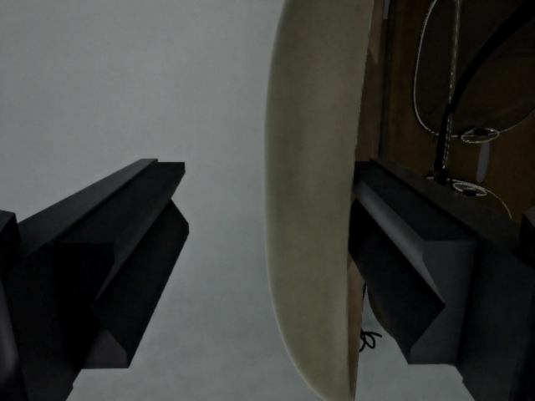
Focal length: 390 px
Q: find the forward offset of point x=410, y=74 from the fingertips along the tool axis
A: About 2.3in
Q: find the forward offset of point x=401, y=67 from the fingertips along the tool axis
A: About 2.3in
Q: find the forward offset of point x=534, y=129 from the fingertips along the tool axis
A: About 1.5in
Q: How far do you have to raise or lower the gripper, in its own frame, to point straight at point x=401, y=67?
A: Up by 1.5in
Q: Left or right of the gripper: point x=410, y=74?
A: Right
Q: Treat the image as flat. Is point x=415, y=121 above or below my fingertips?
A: Above
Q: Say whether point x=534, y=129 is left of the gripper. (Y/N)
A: N
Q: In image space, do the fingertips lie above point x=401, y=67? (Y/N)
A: N
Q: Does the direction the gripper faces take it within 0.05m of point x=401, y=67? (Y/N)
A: N
